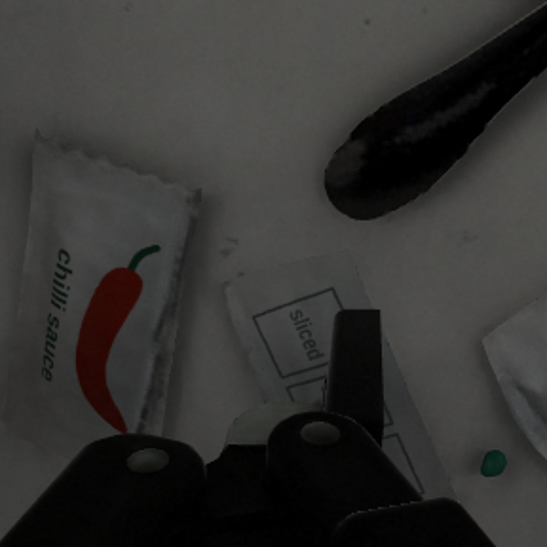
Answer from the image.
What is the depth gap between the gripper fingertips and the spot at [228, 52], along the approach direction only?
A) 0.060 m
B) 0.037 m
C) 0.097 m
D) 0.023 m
C)

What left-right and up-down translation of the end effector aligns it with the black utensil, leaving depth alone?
0.015 m left, 0.016 m up

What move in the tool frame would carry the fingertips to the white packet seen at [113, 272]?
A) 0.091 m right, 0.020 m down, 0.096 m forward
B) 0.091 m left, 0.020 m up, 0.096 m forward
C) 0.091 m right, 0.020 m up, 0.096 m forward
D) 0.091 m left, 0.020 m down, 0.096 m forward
D)

